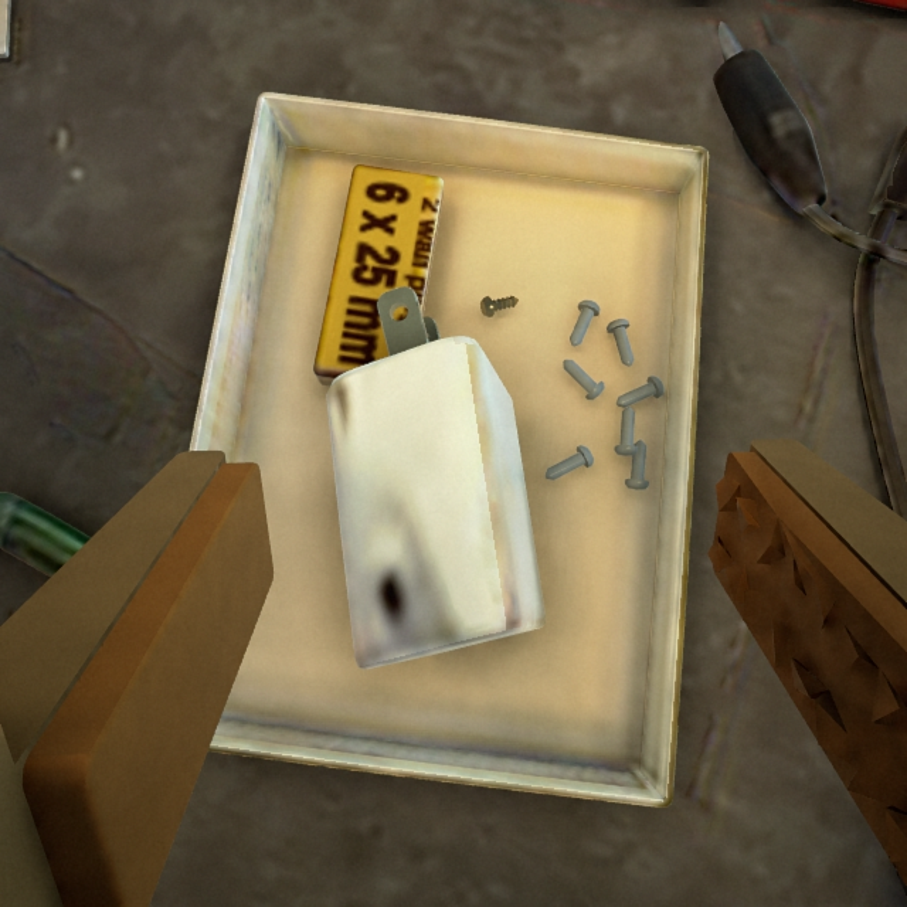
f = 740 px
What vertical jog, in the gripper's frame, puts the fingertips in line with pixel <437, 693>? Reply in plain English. The TCP, moving up or down in the gripper's own frame to center on pixel <437, 693>, needs to go 5.7 cm down.
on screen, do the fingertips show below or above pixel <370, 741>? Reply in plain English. In the image, the fingertips are above pixel <370, 741>.
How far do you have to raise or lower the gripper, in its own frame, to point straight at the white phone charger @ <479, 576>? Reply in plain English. The TCP, moving up or down in the tool frame to center on the white phone charger @ <479, 576>, needs to go 1.9 cm down.
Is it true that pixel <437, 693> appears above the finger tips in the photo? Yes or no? No.
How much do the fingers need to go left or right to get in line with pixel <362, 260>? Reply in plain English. The lateral shift required before the jaws line up with pixel <362, 260> is 1.9 cm to the left.
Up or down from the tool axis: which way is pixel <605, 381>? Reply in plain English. To aim directly at pixel <605, 381>, the end effector must shift, in its own frame, down.
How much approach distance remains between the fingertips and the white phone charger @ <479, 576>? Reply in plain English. The along-axis distance from the fingertips to the white phone charger @ <479, 576> works out to 1.9 cm.
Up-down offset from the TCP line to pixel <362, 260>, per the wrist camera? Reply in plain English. In the wrist camera image, the vertical offset of pixel <362, 260> from the gripper's pointing line is 1.1 cm up.
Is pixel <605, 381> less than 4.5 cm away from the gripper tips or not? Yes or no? no
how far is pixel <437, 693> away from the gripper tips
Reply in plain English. The distance separating pixel <437, 693> from the fingertips is 7.0 cm.
